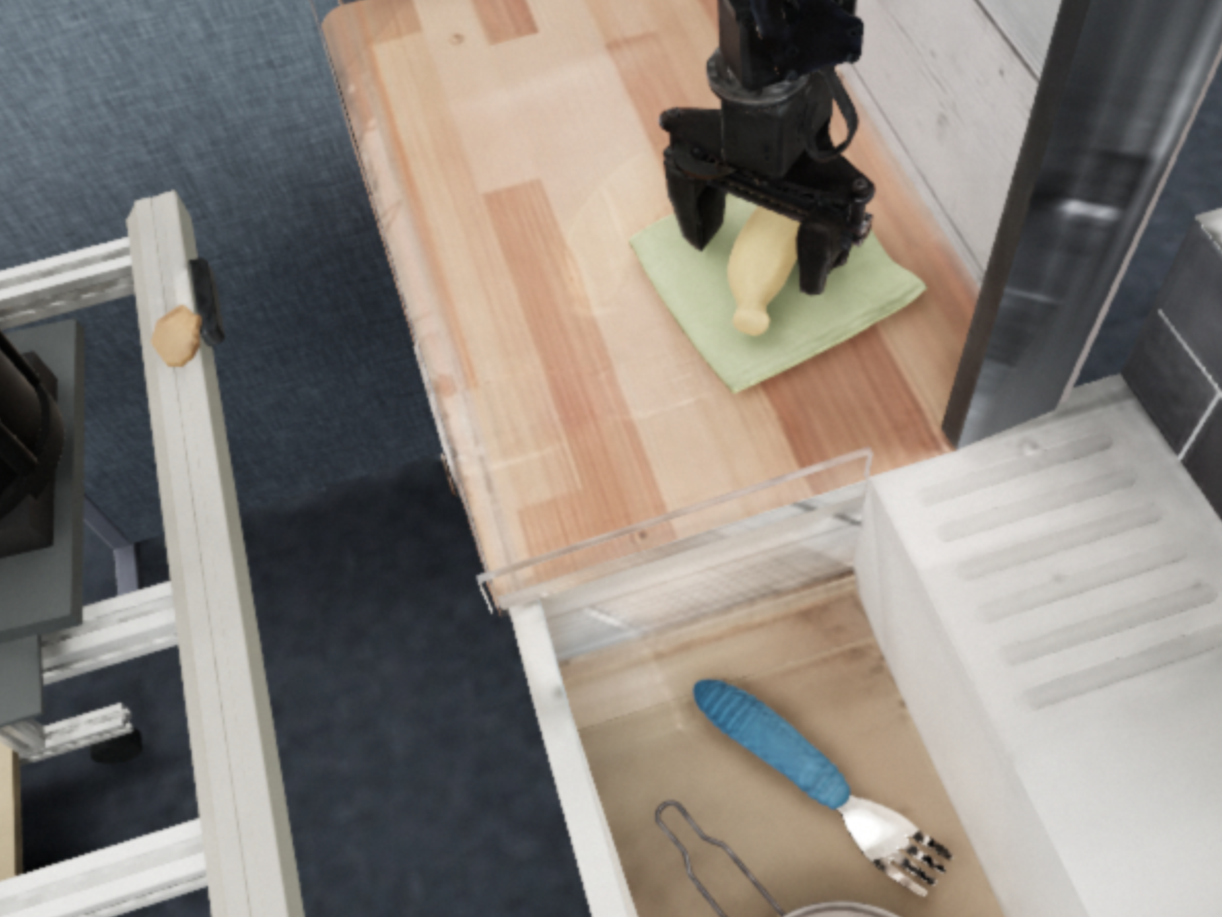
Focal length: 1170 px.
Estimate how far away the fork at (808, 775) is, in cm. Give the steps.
True size: about 11.8 cm
Edge pixels: (694, 685), (903, 851)
Size in the image = sqrt((903 - 694)^2 + (851 - 685)^2) = 267 px
Depth = focal length * true size / size in the image = 1170 * 11.8 / 267 = 51.7 cm
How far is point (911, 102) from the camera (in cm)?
54.8
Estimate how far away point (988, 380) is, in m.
0.456
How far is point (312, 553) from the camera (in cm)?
112.8
